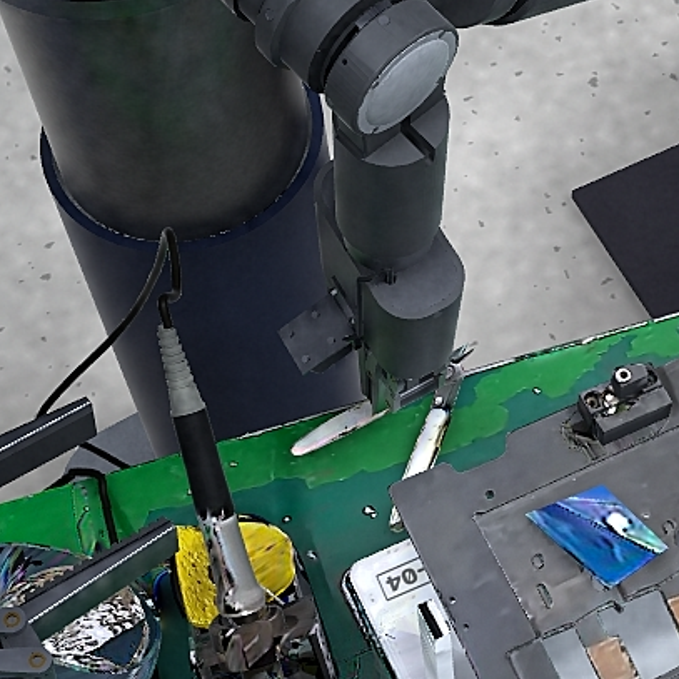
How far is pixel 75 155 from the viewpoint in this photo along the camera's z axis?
1058 millimetres

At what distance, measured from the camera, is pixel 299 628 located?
0.894 metres

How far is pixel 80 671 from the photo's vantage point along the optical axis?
0.839m

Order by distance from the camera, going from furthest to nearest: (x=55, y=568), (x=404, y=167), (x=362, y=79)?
(x=55, y=568) > (x=404, y=167) > (x=362, y=79)

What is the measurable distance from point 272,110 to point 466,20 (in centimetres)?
27.8

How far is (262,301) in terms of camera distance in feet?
3.849

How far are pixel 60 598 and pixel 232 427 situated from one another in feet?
2.027

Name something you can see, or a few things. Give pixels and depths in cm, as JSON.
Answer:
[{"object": "flat blue rectangle", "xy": [618, 531], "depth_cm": 88.2}]

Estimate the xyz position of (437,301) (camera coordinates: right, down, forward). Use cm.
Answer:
(4.5, -1.7, 83.2)

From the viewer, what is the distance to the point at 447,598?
874 millimetres

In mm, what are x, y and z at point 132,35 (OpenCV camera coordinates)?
(-106, -155, 937)

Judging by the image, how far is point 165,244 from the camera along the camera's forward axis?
38.08 inches

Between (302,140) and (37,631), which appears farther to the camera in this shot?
(302,140)

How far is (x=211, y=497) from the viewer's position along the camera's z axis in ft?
2.912

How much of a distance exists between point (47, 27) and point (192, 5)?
0.252ft

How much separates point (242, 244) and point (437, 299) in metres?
0.299

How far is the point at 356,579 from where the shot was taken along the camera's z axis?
0.995 m

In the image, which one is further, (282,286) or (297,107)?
(282,286)
